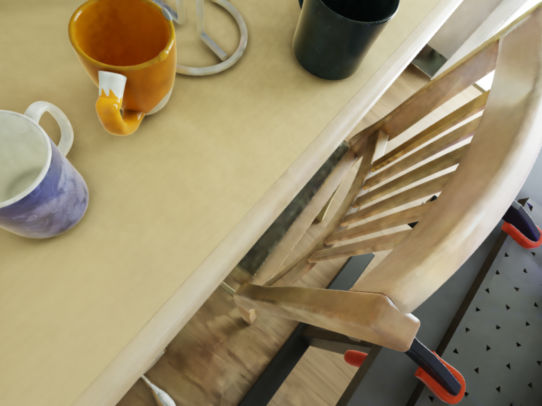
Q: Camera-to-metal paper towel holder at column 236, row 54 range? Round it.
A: I'd estimate 16 inches.
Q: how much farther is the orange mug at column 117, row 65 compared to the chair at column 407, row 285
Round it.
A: Just about 4 inches.
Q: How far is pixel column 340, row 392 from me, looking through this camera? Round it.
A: It's about 40 inches away.
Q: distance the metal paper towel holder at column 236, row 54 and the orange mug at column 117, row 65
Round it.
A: Best guess: 5 inches.
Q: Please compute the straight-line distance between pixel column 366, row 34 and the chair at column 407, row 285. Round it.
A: Just about 11 inches.
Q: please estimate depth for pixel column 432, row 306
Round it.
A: Looks like 13 inches.
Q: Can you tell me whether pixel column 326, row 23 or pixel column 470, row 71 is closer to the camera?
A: The closer one is pixel column 326, row 23.
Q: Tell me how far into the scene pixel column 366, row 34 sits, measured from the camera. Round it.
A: Approximately 14 inches.
